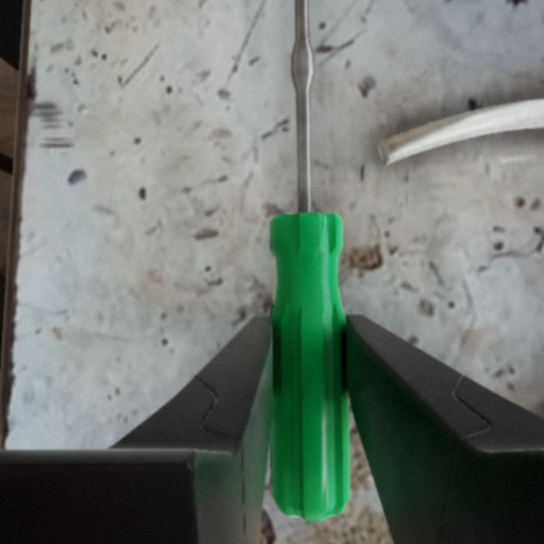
Input: Point [358, 446] vs the small green handled screwdriver at [298, 469], which is nearer the lens?
A) the small green handled screwdriver at [298, 469] B) point [358, 446]
Output: A
Input: What is the distance between the camera and the curved white rod at [419, 141]?
A) 2.7 inches B) 4.6 inches
Output: B
Input: Please compute the straight-line distance between point [35, 108] and the curved white rod at [419, 141].
A) 2.7 inches B) 4.1 inches C) 1.8 inches D) 6.1 inches
Output: B
